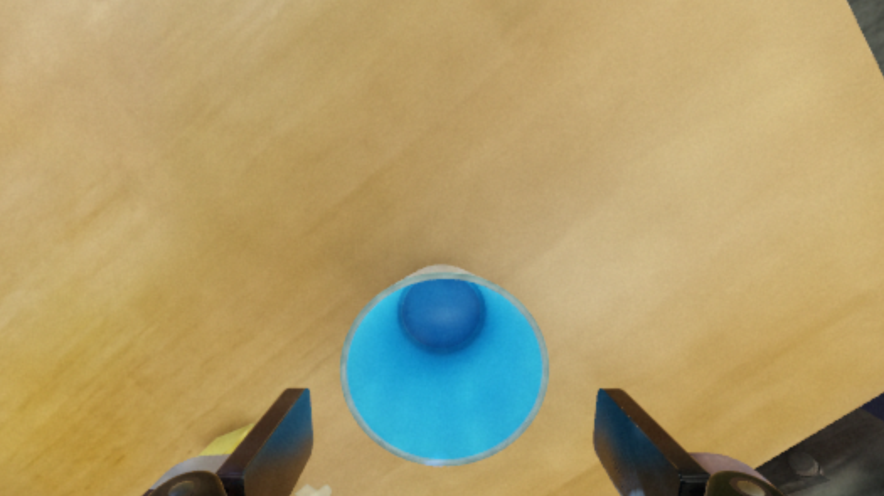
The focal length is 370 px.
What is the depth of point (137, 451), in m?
0.236
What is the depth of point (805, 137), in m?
0.198
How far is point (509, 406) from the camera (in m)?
0.153
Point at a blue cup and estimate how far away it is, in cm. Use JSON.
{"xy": [443, 333], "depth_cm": 21.7}
